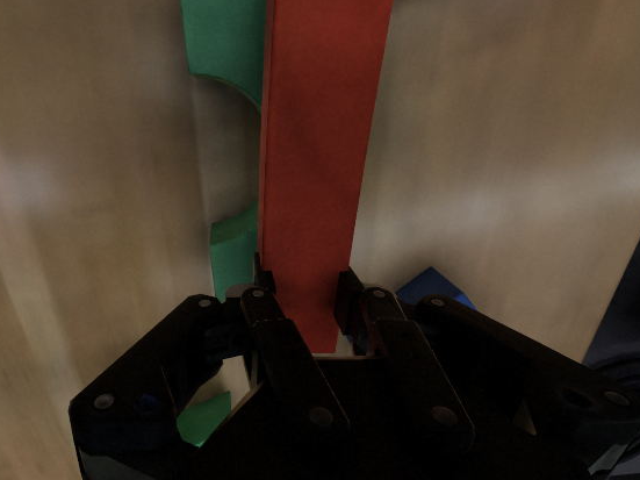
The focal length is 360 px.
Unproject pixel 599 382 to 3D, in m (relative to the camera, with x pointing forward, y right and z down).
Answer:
(0.102, 0.065, 0.036)

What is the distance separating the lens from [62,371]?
0.22 metres

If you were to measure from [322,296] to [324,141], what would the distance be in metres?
0.06

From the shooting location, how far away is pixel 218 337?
111mm

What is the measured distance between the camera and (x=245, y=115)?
194 mm

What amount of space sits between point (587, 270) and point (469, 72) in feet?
0.56

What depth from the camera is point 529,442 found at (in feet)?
0.28

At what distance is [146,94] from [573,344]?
13.97 inches

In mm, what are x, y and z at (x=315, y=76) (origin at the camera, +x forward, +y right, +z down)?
(123, -5, -52)

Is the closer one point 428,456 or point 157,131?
point 428,456

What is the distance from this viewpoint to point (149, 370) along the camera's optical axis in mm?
78

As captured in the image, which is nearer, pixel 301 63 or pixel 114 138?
pixel 301 63

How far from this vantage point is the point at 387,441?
2.99 inches

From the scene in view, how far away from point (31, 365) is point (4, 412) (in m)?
0.06

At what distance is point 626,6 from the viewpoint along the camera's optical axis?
0.23 metres

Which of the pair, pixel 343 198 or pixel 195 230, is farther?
pixel 195 230

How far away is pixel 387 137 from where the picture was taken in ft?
0.72
